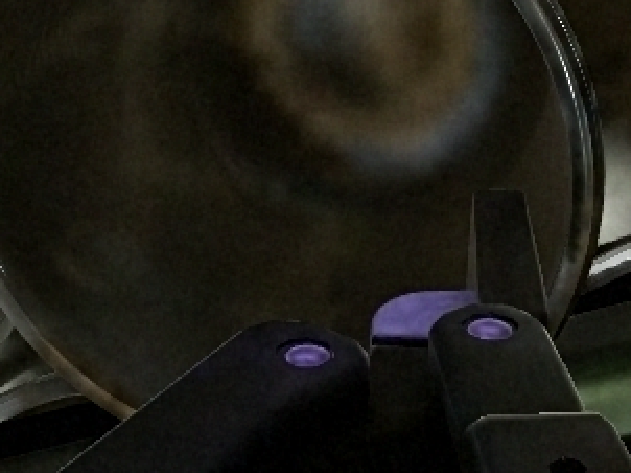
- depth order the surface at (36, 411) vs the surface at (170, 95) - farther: The surface at (36, 411).
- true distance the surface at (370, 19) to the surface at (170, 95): 4 centimeters.
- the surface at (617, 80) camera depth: 25 centimeters.
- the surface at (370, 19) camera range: 26 centimeters.
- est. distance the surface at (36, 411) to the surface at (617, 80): 17 centimeters.
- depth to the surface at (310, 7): 26 centimeters.
